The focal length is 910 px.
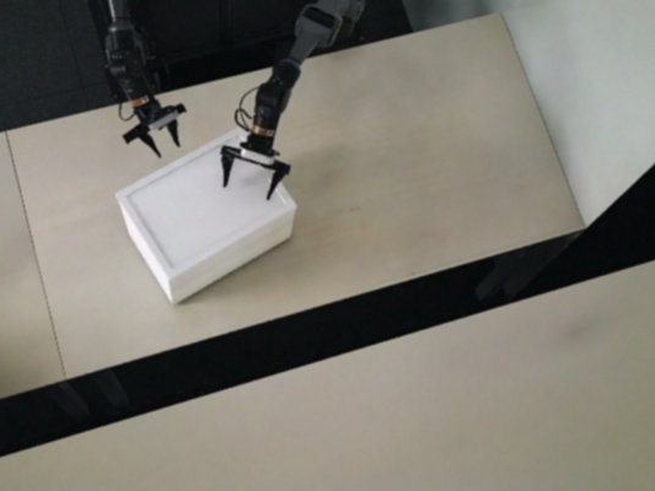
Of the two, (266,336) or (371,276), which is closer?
(371,276)

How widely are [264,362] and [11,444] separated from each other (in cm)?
83.1

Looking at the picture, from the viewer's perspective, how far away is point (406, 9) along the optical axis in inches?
137.59

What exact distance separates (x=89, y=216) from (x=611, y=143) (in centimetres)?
131.8

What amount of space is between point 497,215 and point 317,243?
0.492 meters

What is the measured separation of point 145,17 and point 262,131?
720mm

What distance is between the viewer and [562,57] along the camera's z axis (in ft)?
7.718

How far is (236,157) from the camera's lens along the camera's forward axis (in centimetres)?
209.2

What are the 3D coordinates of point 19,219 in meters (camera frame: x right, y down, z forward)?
(-0.790, -0.068, 2.299)

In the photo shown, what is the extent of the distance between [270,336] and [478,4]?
1.259 metres

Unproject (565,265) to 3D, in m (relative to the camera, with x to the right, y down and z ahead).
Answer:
(0.843, 0.072, 3.227)

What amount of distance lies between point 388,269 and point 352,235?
0.434 feet

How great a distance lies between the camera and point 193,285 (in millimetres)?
2220

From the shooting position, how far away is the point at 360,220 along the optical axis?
2.395 metres

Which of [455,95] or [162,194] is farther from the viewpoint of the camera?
[455,95]

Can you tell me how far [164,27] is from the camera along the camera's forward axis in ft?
8.291

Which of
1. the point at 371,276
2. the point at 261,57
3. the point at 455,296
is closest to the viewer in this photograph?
the point at 371,276

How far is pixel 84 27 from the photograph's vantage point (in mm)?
3341

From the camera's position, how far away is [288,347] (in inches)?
119.17

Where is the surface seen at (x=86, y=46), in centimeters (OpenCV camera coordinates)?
(-88.8, -73.6, 331.8)

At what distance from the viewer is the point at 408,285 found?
3.143 meters

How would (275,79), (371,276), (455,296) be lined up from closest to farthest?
1. (275,79)
2. (371,276)
3. (455,296)

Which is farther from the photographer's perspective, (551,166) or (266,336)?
(266,336)
